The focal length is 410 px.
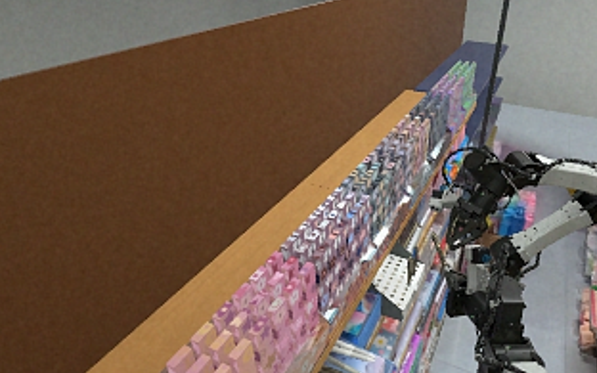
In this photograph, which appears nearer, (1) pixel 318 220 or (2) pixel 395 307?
(1) pixel 318 220

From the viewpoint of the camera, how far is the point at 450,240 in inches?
34.14

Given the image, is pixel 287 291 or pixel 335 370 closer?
pixel 287 291

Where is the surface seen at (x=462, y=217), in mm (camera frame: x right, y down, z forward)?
(360, 72, 861)

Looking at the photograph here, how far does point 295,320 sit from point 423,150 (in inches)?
26.48

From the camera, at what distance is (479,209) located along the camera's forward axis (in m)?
0.84

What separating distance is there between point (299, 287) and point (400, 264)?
1.916 ft

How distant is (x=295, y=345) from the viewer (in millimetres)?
680

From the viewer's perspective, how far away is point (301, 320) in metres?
0.67

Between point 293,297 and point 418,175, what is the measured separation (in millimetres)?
628

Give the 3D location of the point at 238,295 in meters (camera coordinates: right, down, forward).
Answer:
(-0.081, 0.156, 0.627)

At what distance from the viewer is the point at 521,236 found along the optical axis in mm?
979

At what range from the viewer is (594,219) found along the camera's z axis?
35.04 inches

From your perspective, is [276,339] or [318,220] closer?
[276,339]

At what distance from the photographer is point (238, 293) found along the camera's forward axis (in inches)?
24.81

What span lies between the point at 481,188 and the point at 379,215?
0.803 feet

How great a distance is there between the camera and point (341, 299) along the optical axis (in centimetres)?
77.6
